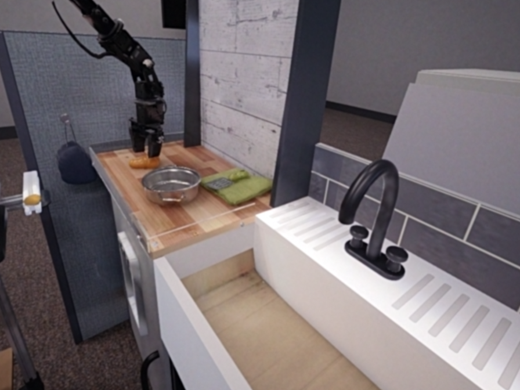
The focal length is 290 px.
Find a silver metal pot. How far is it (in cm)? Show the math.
Position in the image: (173, 187)
Edge pixels: (145, 194), (200, 176)
Apparent size = √((200 − 145)² + (194 − 176)²) = 58 px
True size ≈ 9.5 cm
Distance from the camera = focal length × true size / apparent size = 290 × 9.5 / 58 = 47.5 cm
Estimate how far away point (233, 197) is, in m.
0.473
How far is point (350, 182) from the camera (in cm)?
43.7
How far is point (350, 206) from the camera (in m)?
0.273
